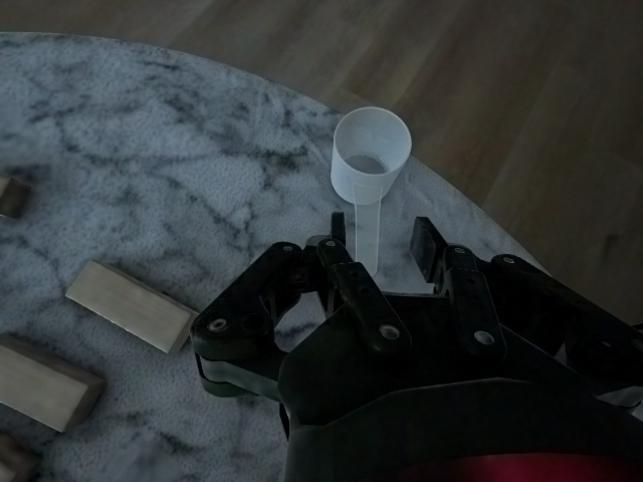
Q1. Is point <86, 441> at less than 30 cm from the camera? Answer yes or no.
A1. yes

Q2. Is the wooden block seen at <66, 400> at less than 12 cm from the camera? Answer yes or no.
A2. no

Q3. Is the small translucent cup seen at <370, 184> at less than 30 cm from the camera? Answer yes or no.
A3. yes

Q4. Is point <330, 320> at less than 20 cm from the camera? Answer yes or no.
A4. yes

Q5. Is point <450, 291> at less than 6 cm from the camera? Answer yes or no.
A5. no

